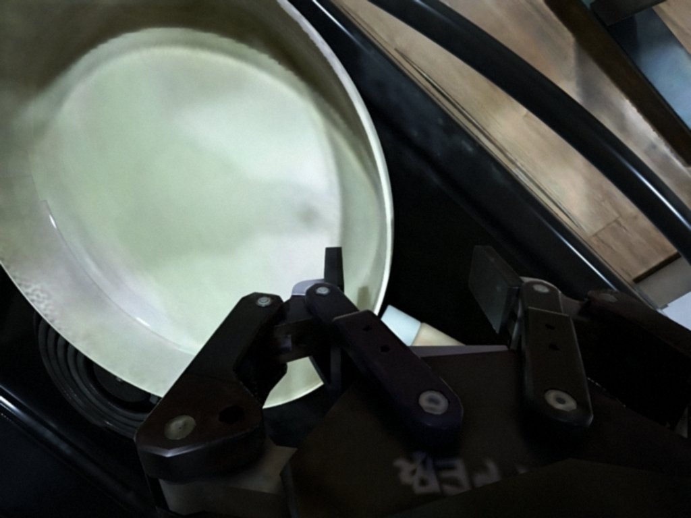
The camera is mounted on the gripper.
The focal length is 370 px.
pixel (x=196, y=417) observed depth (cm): 7.3
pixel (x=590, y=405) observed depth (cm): 7.2
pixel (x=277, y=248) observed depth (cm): 26.1
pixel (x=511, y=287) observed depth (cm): 12.9
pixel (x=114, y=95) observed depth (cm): 24.4
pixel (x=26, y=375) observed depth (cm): 43.4
